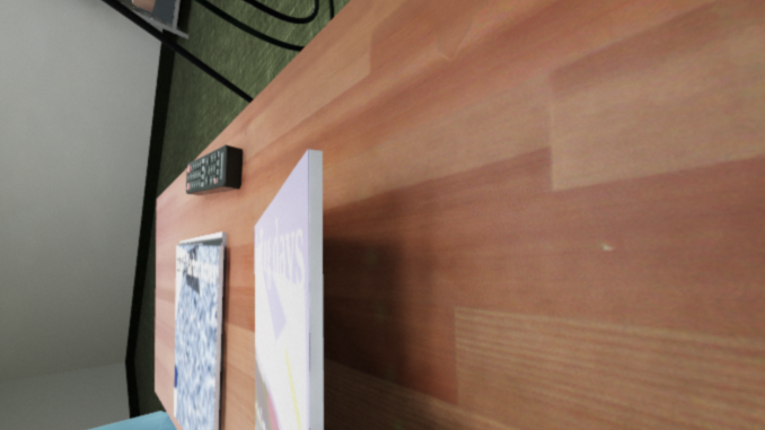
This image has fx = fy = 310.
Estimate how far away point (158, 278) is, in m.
0.695
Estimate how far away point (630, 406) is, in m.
0.093
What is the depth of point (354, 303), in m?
0.189
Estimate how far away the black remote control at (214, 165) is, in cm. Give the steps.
Actual span ≈ 4.7 cm
Edges: (214, 151), (214, 192)
Span in the image = 192 - 151 = 41 px
Depth = focal length · actual span / span in the image = 310 · 4.7 / 41 = 35.5 cm
